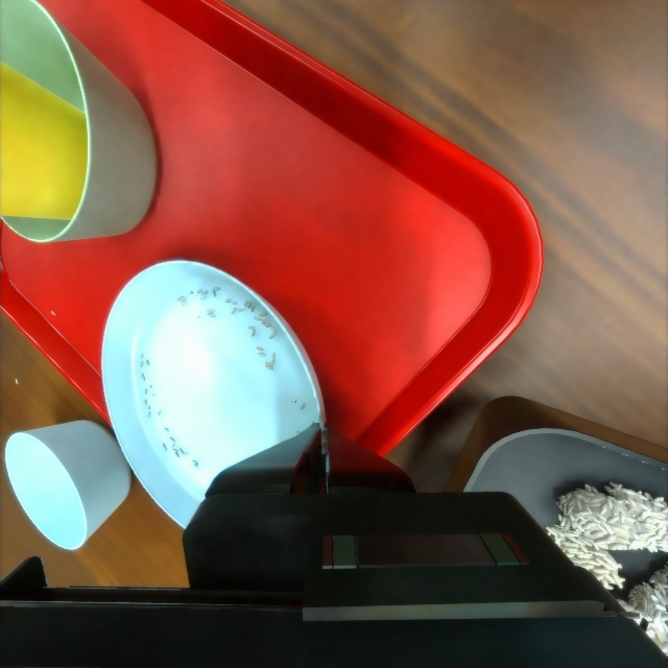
Depth ordering question: the spot at pixel [135, 542] in front of the spot at pixel [319, 94] relative to the camera?
1: Yes 2: No
Answer:
2
how far away is the spot at pixel [605, 527] from the camera in this shot
1: 0.043 metres 2: 0.112 metres 3: 0.182 metres 4: 0.069 metres
Answer:
2
What is the true 3D distance from the spot at pixel [319, 94] to the spot at pixel [378, 324]?
1: 0.054 metres 2: 0.117 metres 3: 0.012 metres 4: 0.025 metres
Answer:
2
